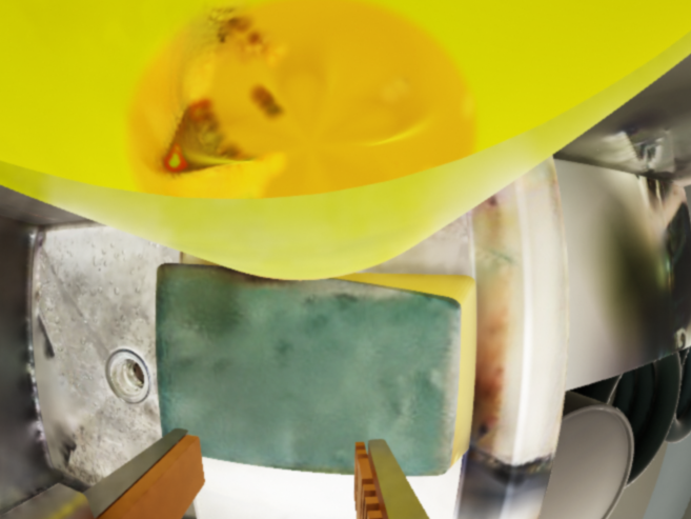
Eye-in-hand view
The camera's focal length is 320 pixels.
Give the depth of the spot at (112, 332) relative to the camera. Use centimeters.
about 40.5cm
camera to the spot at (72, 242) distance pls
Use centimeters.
about 40.6cm
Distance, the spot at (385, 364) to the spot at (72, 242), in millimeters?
about 562mm
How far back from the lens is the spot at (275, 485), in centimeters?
about 12.1cm
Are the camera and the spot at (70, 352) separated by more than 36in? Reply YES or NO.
NO
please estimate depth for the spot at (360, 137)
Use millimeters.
about 138mm
